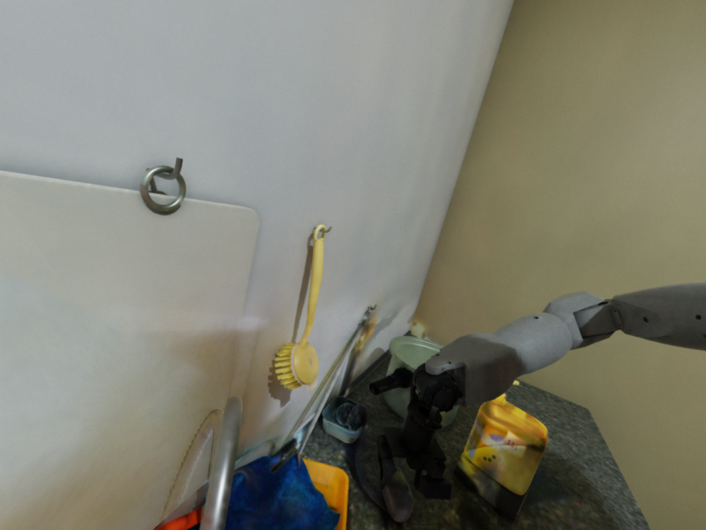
[request] How far away from the viewer does the long thin metal rod at pixel (298,458) sit?
[reply] Approximately 54.7 centimeters.
[request] Could you check which is nearer to the camera, the yellow scrub brush at pixel (305,357) or the surface at (132,60)?
[reply] The surface at (132,60).
[request] Looking at this photo, what's the depth of the metal tap at pixel (225,474)?
[reply] Approximately 24.2 centimeters.
[request] Does the surface at (447,298) appear closer to the camera than the grey plastic dish at pixel (338,428) in this picture? (Y/N)
[reply] N.
[request] Which one is more in the foreground, the surface at (500,243) or the surface at (21,117)?
[reply] The surface at (21,117).
[request] What depth does the camera see the surface at (105,445) at?
[reply] Approximately 25.6 centimeters.
[request] Is the surface at (664,386) more distant from the camera than 250 centimeters? (Y/N)
[reply] N.
[request] I want to know how far the surface at (678,112) is from the camera.
[reply] Approximately 106.6 centimeters.
